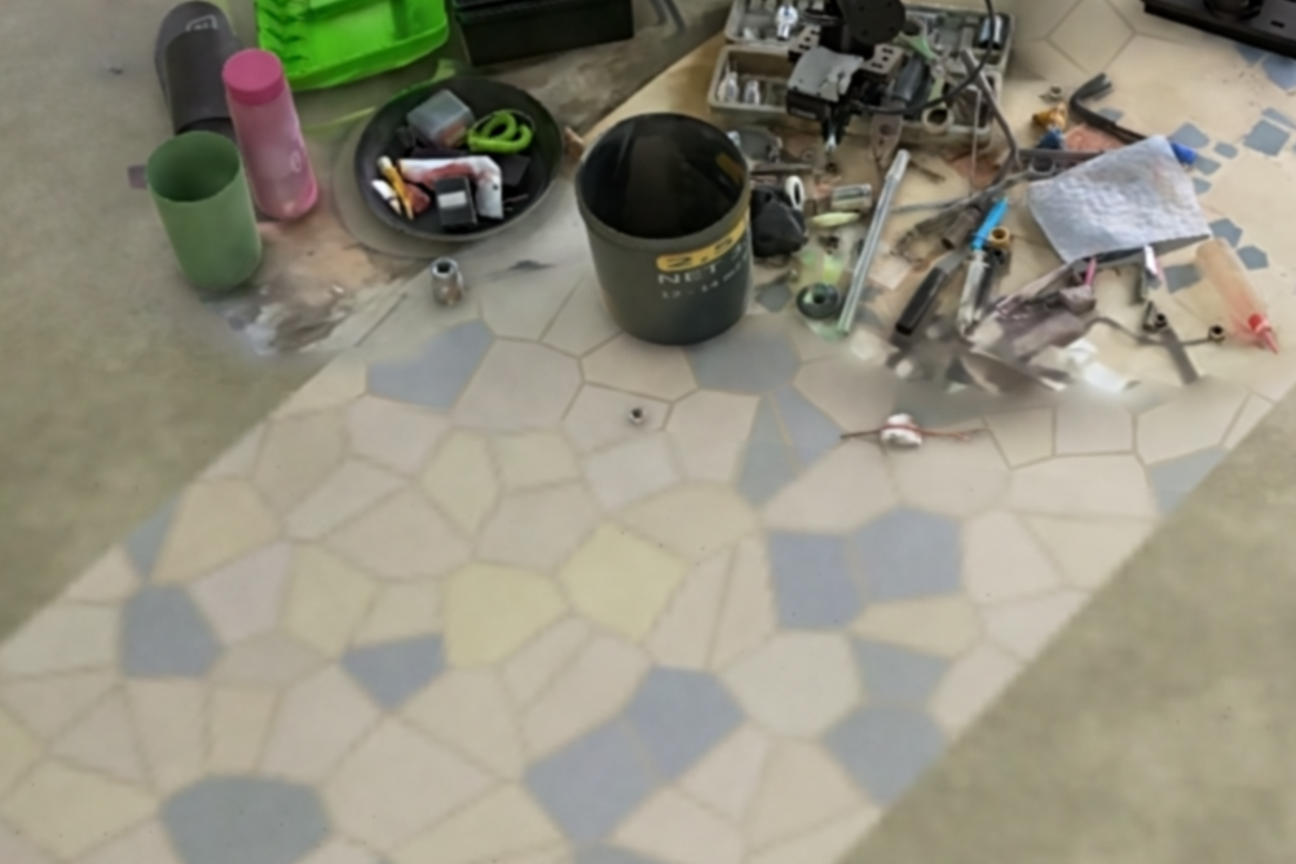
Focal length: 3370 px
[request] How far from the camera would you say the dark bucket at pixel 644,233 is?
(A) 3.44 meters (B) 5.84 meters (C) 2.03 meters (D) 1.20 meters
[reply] (A) 3.44 meters
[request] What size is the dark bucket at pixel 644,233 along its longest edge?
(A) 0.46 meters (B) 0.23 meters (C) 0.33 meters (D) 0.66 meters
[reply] (B) 0.23 meters
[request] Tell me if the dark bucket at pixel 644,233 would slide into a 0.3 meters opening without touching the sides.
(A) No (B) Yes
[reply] (B) Yes
